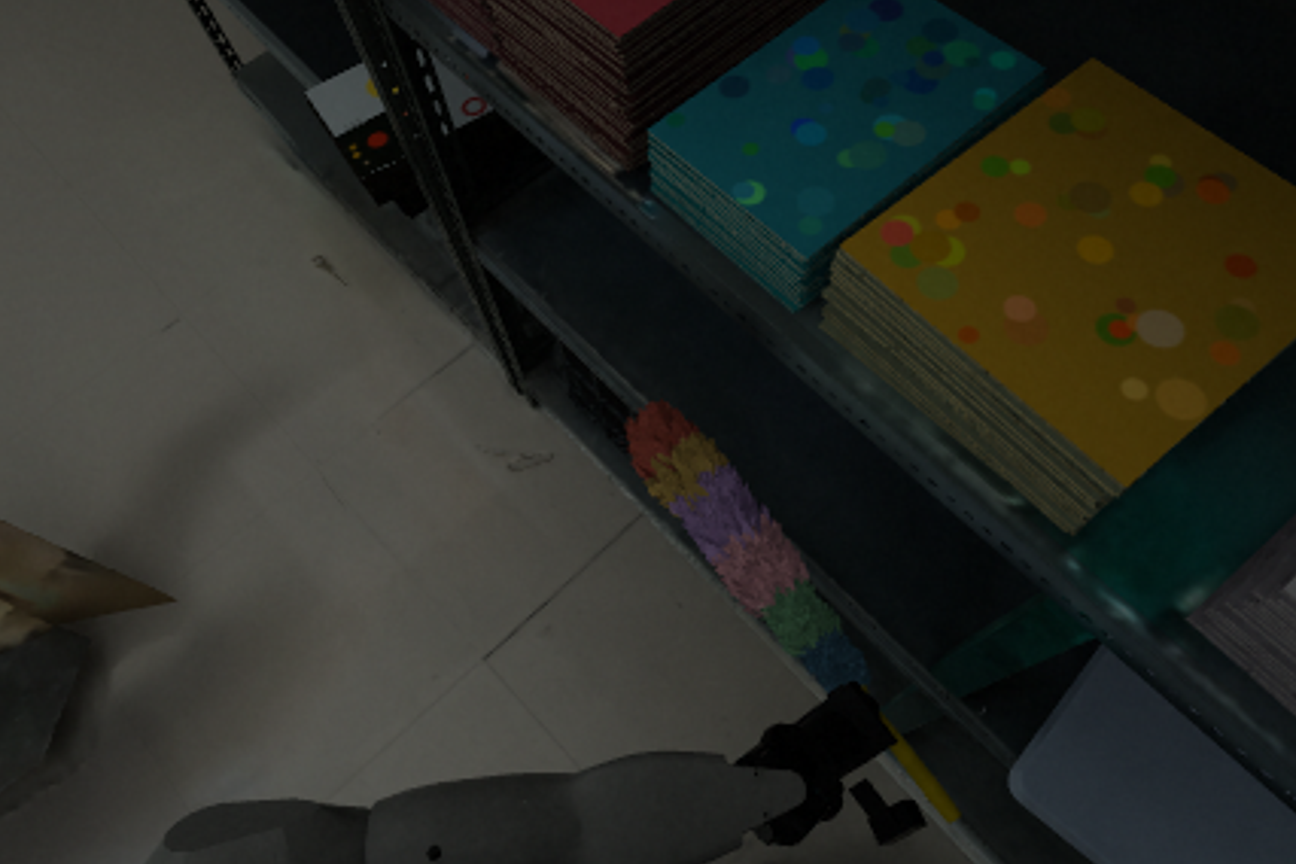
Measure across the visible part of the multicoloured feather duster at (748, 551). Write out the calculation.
True span ≈ 8.5 cm
Edge pixels: (720, 574), (781, 527)
Apparent span = sqrt((781 - 720)^2 + (574 - 527)^2) = 77 px
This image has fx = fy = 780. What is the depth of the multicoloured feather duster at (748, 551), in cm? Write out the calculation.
Distance = focal length * true span / apparent span = 780 * 8.5 / 77 = 86.1 cm
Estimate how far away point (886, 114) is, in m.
0.674
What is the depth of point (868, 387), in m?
0.657
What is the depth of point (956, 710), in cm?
96.4
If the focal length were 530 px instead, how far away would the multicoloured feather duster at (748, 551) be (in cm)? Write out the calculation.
Distance = focal length * true span / apparent span = 530 * 8.5 / 77 = 58.5 cm
